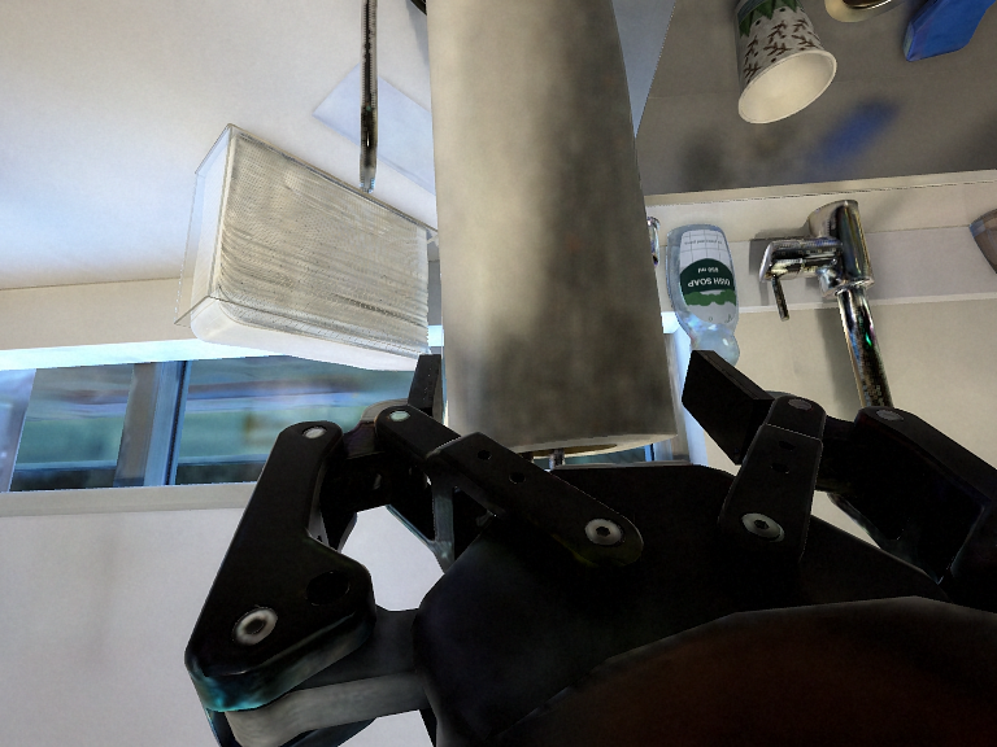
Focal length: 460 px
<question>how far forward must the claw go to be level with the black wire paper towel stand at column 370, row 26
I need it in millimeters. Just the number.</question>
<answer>67</answer>
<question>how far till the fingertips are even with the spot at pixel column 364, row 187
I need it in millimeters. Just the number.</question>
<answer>55</answer>
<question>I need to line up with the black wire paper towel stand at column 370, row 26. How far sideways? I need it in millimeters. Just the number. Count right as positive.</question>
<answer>-67</answer>
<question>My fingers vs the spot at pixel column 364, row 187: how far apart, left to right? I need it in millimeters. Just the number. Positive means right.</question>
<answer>-74</answer>
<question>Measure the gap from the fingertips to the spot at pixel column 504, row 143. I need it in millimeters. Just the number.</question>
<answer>82</answer>
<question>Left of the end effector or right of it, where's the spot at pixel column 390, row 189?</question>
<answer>left</answer>
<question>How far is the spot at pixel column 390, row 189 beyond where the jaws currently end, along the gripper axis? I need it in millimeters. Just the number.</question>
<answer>415</answer>
